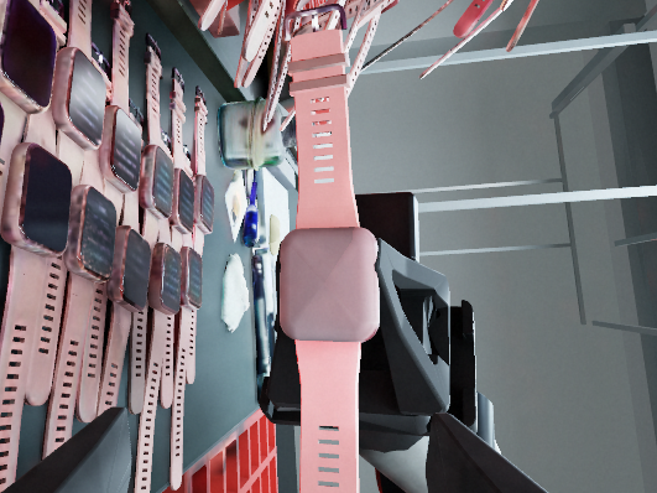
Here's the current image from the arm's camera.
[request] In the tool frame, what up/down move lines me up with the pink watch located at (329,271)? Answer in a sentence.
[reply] Shift 2.8 cm down.
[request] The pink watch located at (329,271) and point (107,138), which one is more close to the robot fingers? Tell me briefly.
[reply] Should be the pink watch located at (329,271).
